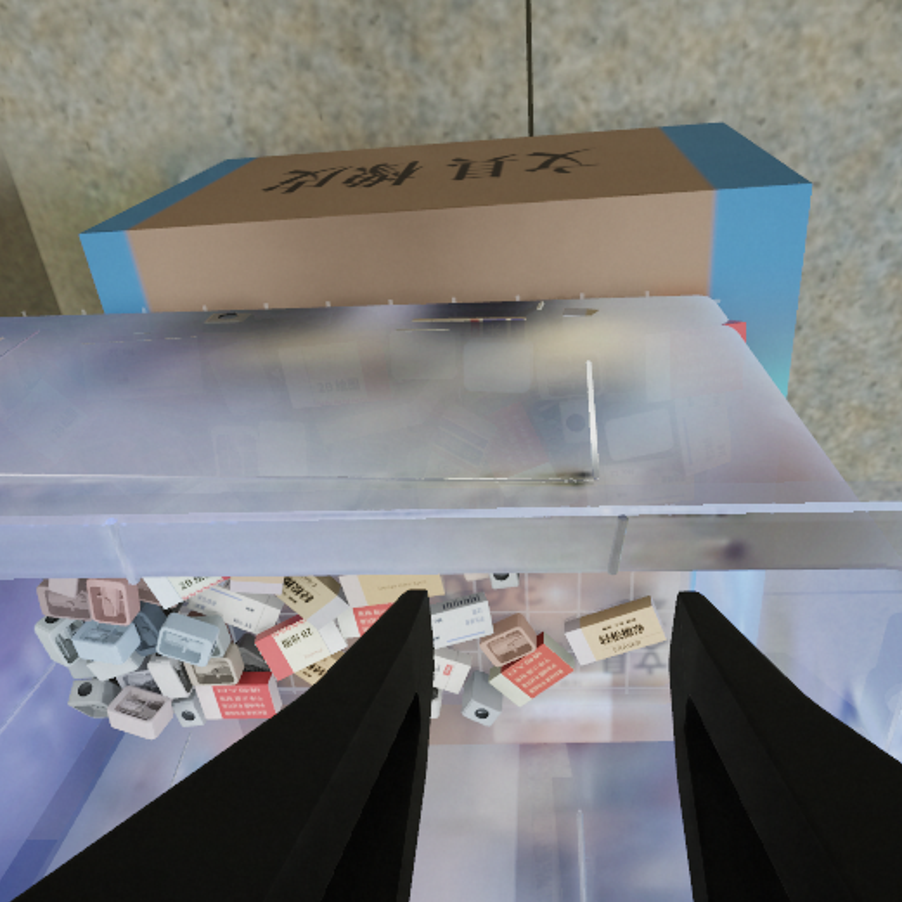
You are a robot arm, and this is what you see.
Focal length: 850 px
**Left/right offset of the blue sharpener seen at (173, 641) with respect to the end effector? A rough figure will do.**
0.19 metres left.

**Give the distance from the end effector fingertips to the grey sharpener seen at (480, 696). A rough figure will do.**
0.38 metres.

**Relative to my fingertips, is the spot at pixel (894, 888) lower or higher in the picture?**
Lower.

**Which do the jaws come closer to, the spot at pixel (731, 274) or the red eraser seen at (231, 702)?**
The spot at pixel (731, 274).

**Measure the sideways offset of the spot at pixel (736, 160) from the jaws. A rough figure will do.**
0.09 metres right.

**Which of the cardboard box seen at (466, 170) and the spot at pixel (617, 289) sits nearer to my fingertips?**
The spot at pixel (617, 289).

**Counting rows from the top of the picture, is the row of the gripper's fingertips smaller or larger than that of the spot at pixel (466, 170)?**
Larger.

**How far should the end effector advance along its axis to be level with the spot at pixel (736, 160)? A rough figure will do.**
0.36 metres.

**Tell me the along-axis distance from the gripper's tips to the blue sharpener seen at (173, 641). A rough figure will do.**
0.23 metres.

